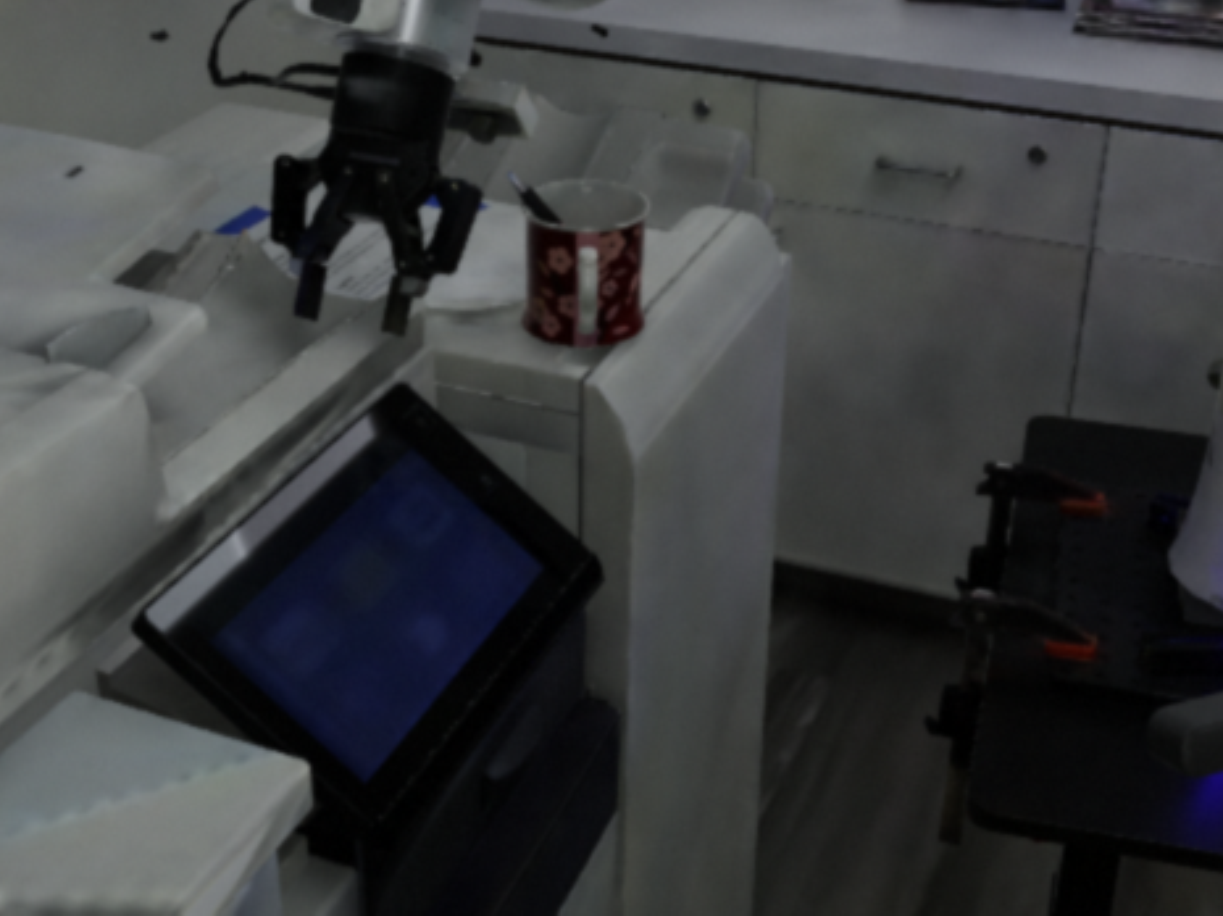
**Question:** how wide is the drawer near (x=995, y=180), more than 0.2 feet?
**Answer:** yes

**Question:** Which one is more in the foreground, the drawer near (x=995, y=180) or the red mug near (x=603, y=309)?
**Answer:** red mug

